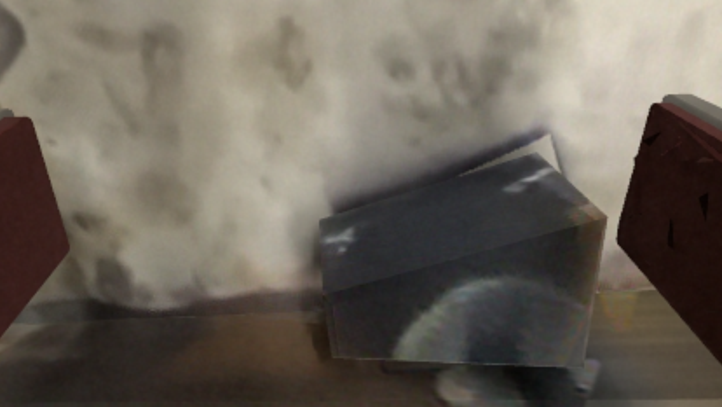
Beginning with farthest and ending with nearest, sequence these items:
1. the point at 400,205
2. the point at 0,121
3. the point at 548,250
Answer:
1. the point at 400,205
2. the point at 548,250
3. the point at 0,121

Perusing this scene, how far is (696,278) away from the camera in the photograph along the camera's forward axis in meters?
0.063

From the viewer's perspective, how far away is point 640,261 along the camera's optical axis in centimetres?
7.5

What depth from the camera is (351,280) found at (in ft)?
0.323

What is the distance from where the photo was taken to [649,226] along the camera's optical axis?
72 mm

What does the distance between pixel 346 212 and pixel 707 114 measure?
7.3 centimetres

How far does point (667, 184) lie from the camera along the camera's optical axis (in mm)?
69

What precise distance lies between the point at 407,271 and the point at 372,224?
2.1 centimetres

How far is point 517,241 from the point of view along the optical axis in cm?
9.6

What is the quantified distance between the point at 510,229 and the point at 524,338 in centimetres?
2.1

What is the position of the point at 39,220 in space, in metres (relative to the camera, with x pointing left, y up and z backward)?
(0.043, -0.002, -0.071)

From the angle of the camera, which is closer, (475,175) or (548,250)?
(548,250)

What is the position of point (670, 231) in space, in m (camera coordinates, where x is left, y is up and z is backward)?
(-0.037, -0.003, -0.068)

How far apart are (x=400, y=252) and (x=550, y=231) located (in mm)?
27

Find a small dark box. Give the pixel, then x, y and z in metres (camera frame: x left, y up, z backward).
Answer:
(518, 299), at (-0.028, -0.017, -0.099)

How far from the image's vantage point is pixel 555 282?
98 millimetres

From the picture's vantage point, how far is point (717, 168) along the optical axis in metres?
0.059

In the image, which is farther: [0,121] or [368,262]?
[368,262]
